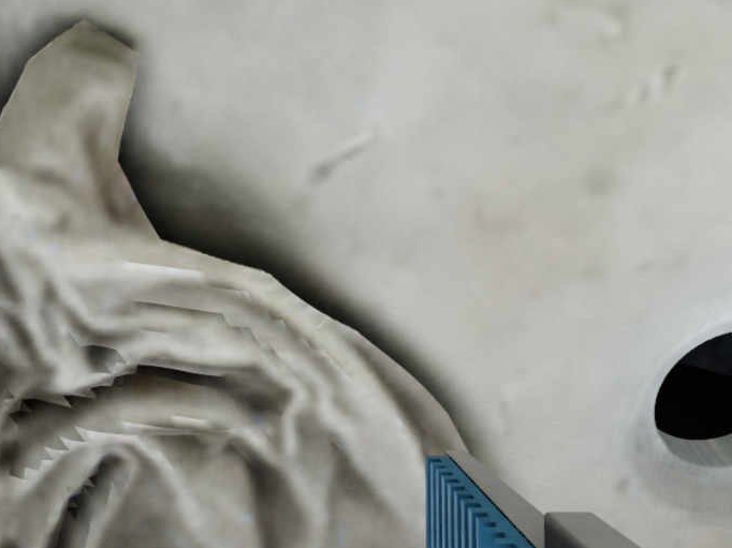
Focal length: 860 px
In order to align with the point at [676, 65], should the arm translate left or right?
Right
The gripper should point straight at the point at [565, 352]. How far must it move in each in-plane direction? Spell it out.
Right eight centimetres, up two centimetres
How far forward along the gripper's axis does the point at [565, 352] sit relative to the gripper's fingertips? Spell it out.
Four centimetres
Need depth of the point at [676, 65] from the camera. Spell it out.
Seventeen centimetres
